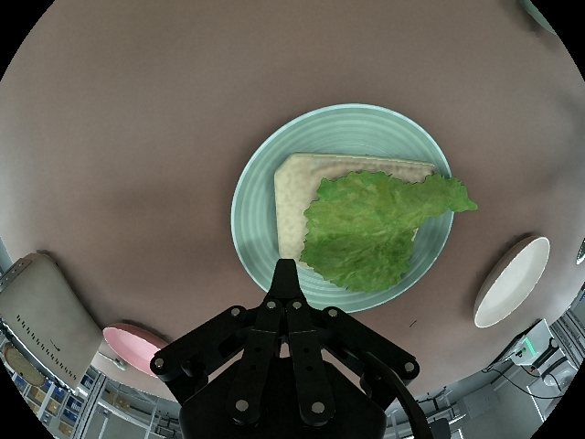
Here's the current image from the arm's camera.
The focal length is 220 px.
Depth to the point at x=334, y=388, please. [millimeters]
Approximately 70 millimeters

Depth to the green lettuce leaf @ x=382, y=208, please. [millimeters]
Approximately 164 millimeters

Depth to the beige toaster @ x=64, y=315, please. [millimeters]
Approximately 225 millimeters

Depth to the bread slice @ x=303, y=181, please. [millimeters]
Approximately 158 millimeters

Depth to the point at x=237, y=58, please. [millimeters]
Approximately 141 millimeters

